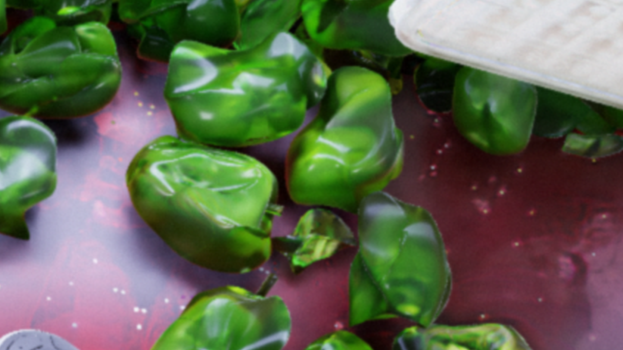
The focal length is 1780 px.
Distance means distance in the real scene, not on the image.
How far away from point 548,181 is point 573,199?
2.6 centimetres

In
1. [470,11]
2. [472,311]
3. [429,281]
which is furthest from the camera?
[472,311]

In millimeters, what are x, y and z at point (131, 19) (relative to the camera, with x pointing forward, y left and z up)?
(1434, 145, 125)

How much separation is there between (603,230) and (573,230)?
0.028m

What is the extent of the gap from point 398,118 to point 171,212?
25.9cm

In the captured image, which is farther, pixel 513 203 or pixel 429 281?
pixel 513 203

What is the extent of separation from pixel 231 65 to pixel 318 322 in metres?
0.213

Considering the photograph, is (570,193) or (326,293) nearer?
(326,293)

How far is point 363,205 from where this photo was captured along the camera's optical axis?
1383mm

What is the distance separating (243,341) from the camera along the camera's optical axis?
1.312m

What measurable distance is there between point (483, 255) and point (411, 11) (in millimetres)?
320

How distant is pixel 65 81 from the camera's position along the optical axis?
53.60 inches

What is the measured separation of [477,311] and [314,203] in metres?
0.160

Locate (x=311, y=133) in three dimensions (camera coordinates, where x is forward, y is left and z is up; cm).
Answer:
(142.3, 0.0, 3.4)

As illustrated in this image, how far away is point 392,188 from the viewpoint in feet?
4.849

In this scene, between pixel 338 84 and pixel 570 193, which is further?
pixel 570 193

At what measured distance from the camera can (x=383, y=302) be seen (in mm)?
1350

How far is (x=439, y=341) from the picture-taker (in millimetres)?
1384

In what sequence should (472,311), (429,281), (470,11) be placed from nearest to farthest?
(470,11), (429,281), (472,311)

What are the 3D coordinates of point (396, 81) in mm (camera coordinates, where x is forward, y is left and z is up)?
(1521, -73, 80)

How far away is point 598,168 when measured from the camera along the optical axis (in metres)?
1.555

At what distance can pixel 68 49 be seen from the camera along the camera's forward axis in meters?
1.353

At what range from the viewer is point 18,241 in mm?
1349
